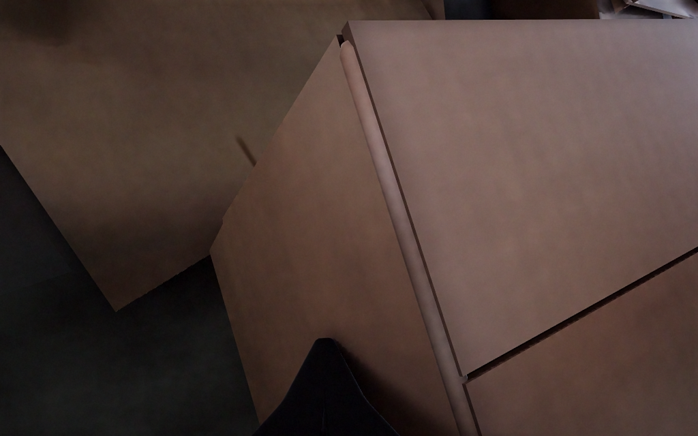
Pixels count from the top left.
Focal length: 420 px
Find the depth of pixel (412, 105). Around 7.6 centimetres.
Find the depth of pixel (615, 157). Around 10.0 centimetres.
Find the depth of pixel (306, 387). Around 8.1 centimetres.
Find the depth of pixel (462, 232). Around 7.5 centimetres.
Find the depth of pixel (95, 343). Around 27.3 centimetres.
